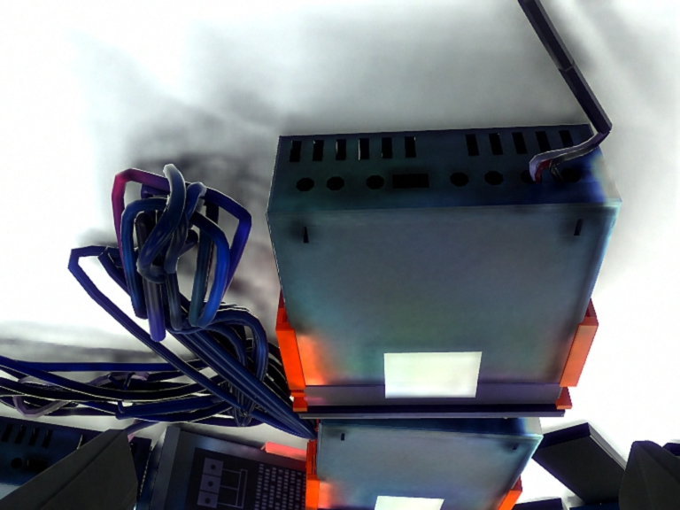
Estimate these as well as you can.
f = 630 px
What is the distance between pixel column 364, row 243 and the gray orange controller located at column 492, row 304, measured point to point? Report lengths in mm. About 36 mm apart.
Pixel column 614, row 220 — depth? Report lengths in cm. Close to 13.0 cm.
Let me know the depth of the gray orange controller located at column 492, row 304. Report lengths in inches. It's 5.9 in away.
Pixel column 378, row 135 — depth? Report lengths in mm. Somewhere near 147 mm.
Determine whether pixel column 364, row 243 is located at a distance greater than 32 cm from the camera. Nope.
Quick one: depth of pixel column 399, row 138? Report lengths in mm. Estimated at 146 mm.
